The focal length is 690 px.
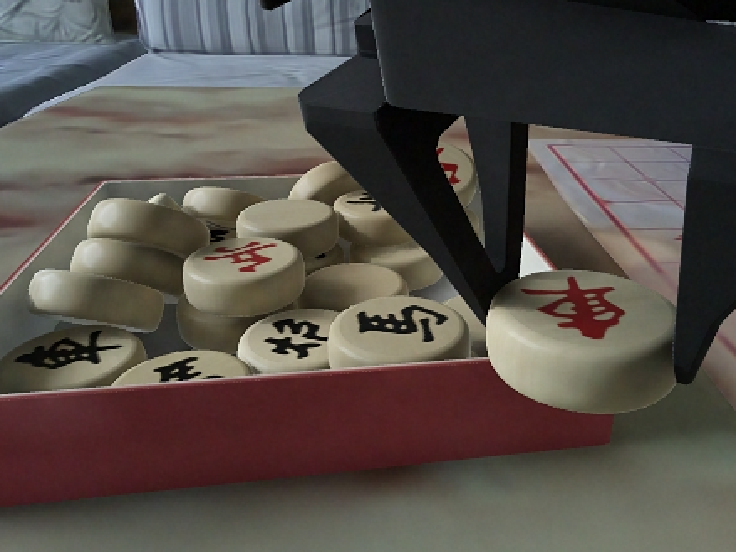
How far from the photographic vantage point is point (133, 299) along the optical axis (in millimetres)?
255

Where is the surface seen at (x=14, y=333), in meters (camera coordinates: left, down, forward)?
(0.123, 0.020, 0.255)

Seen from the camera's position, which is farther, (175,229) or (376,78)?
(175,229)

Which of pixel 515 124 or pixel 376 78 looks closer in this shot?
pixel 376 78

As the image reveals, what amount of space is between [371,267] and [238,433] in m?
0.118

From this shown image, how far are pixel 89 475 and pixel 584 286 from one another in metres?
0.145

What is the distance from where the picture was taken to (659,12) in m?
0.083

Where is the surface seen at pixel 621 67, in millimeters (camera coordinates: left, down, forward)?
(-34, -28, 89)

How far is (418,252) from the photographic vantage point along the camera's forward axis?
1.037 ft

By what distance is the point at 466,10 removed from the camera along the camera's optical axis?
9.6cm

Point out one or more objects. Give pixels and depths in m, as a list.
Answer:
- xiangqi disc (129, 312): 0.254 m

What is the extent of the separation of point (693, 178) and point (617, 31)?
0.022 metres

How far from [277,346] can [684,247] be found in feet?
0.534

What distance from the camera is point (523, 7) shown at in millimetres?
91

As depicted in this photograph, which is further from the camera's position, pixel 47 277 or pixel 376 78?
pixel 47 277

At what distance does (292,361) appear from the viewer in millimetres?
233

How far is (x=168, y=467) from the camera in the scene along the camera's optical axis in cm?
20.3

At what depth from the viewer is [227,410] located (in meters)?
0.197
